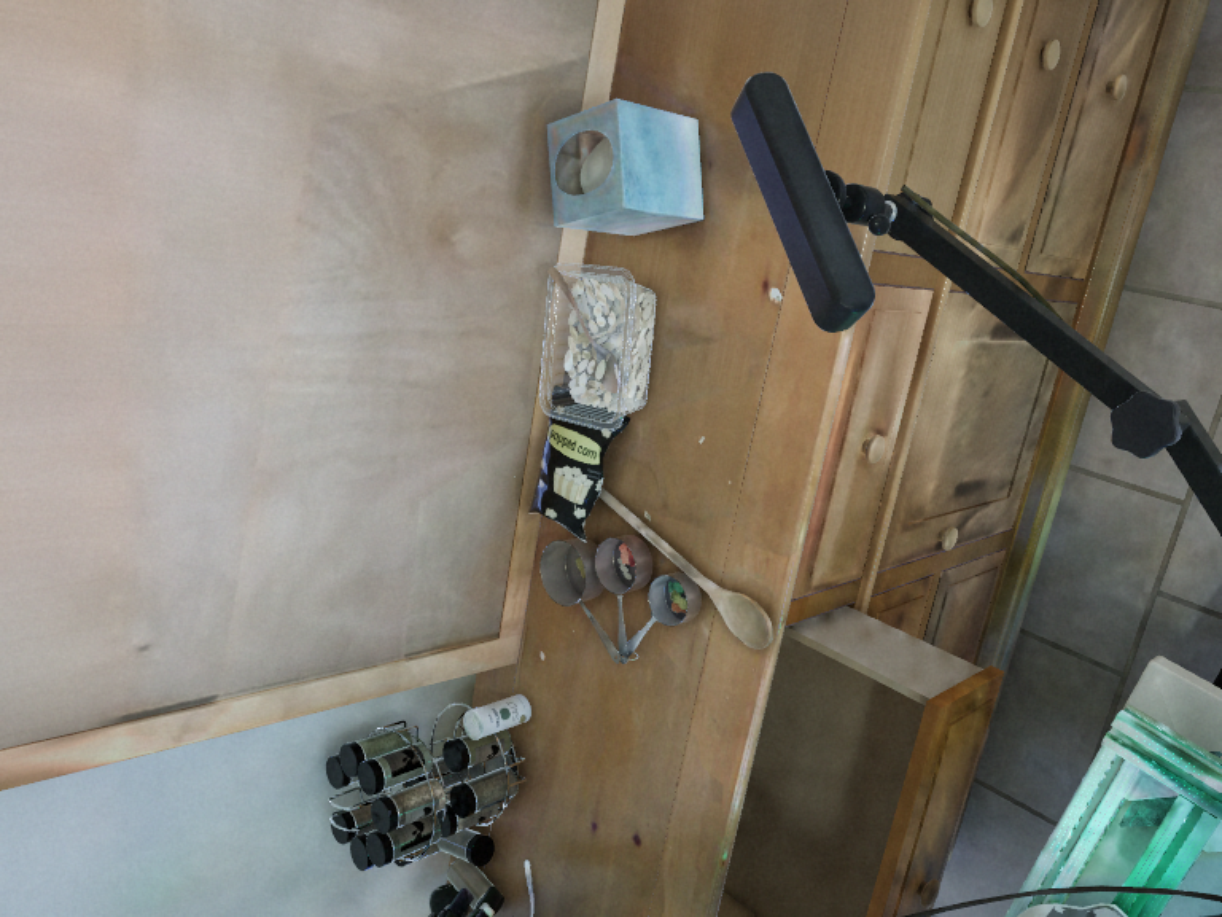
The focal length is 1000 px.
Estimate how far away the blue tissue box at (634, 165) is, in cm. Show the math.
Real size ≈ 16.7 cm
Edges: (550, 171), (700, 162)
Size in the image = √((700 − 550)² + (171 − 162)²) = 150 px
Depth = focal length × real size ÷ size in the image = 1000 × 16.7 ÷ 150 = 111.3 cm
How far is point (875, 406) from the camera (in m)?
1.200
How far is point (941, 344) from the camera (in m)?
1.286
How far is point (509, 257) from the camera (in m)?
1.185
